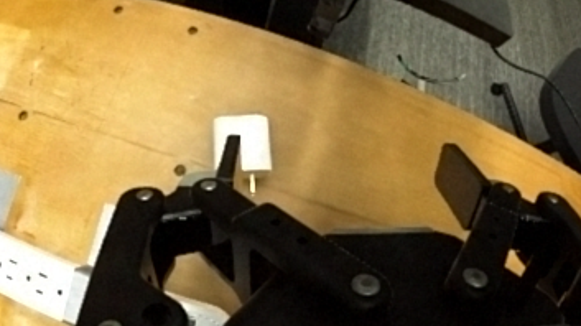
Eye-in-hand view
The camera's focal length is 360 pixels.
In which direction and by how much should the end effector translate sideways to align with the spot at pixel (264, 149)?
Left 1.5 in
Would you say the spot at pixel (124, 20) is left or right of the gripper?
Left
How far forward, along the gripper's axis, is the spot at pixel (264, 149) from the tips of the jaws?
3.6 in
